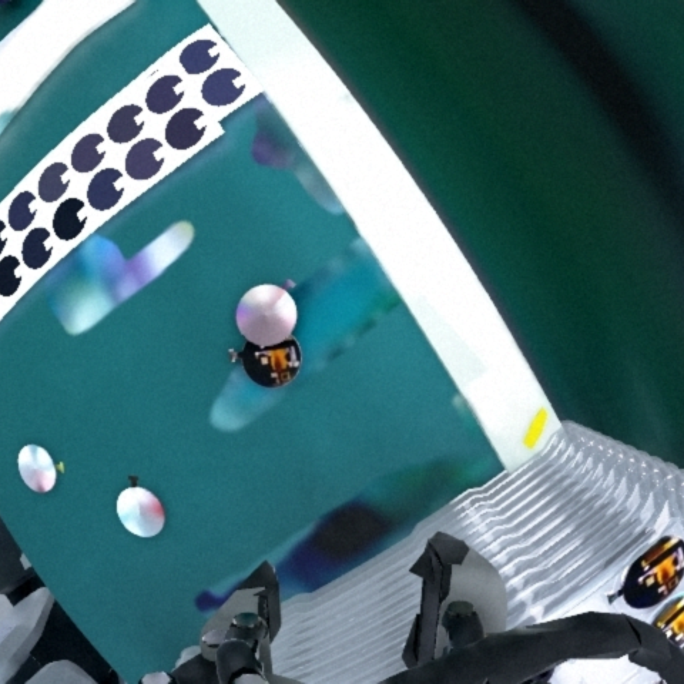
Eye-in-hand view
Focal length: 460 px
<question>Sideways move to line up with the round disc seen at (260, 317), please. In cm, please.</question>
<answer>Something like 7 centimeters left.</answer>
<question>If I want the fingers aimed exactly at the white sticker sheet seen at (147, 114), how do I shift them without going forward, in cm?</question>
<answer>Shift it 17 centimeters left and 28 centimeters up.</answer>
<question>Sideways adjustment for the spot at (100, 210), in cm?</question>
<answer>For the spot at (100, 210): 21 centimeters left.</answer>
<question>In order to align with the spot at (280, 371), should the arm translate left or right?</question>
<answer>Left, no doubt.</answer>
<question>I need the approach-axis distance from the fingertips to the white sticker sheet. In cm, please.</question>
<answer>That'd be 17 centimeters.</answer>
<question>Does the robot need to move its hand up or down, as its camera sees things, to point at the round disc seen at (260, 317)?</question>
<answer>It has to go up to point at the round disc seen at (260, 317).</answer>
<question>If I want the jaws centered on the spot at (280, 371) vertically in the wrist view, how far up or down do I go, in cm?</question>
<answer>I'd say 7 centimeters up.</answer>
<question>What's the image-vertical offset of the spot at (100, 210) from the gripper's line in the wrist camera, in cm?</question>
<answer>About 20 centimeters up.</answer>
